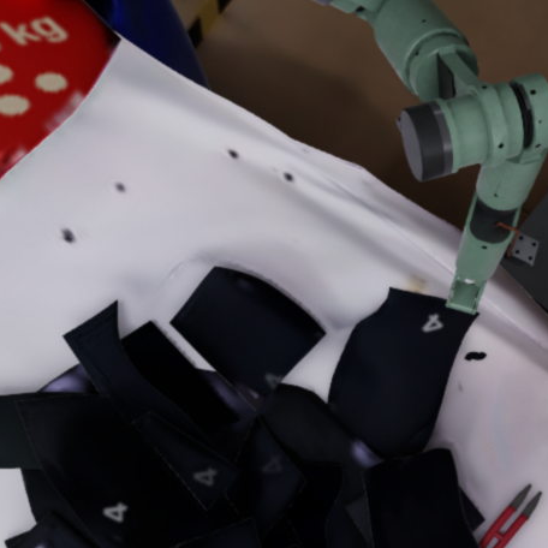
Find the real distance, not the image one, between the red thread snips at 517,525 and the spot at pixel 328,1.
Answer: 64.5 cm.
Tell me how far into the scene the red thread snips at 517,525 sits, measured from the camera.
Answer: 92.3 cm.
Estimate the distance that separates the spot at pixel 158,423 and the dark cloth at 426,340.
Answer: 35.7 cm.
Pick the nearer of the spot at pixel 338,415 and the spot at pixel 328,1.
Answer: The spot at pixel 328,1.
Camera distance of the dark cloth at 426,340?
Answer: 98.4 cm.
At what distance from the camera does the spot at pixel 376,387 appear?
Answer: 98.3 cm.
